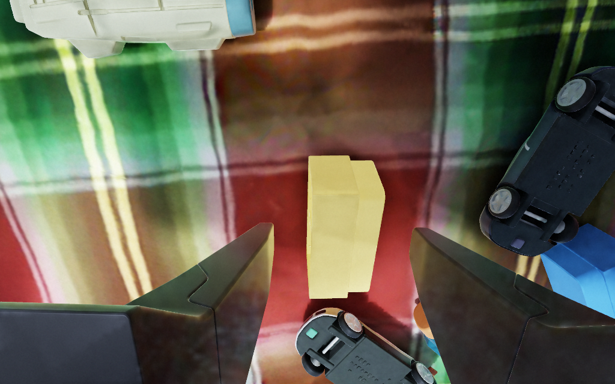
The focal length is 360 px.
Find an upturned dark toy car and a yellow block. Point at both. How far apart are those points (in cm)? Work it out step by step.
Upturned dark toy car: pixel (533, 212), depth ≈ 11.9 cm
Yellow block: pixel (351, 211), depth ≈ 10.3 cm
Offset in the image plane ≈ 6.2 cm
Depth offset = 11.9 − 10.3 = 1.6 cm
Total distance = √(offset in the image plane² + depth offset²) = √(6.2² + 1.6²) = 6.4 cm
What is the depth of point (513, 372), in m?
0.063
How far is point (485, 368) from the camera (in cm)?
7.1
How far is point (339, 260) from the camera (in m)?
0.114
